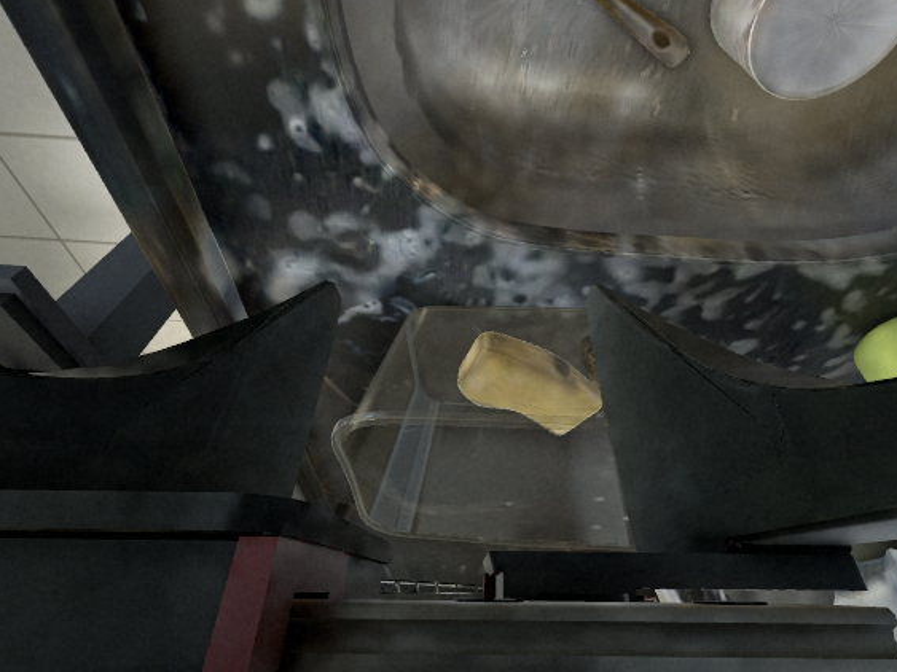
Q1. fingertips to point (x=297, y=136) under 30cm?
A1. yep

Q2. how far point (x=327, y=62) from gripper fingers
Measure in cm. Reply in plain English.
A2. Close to 10.6cm.

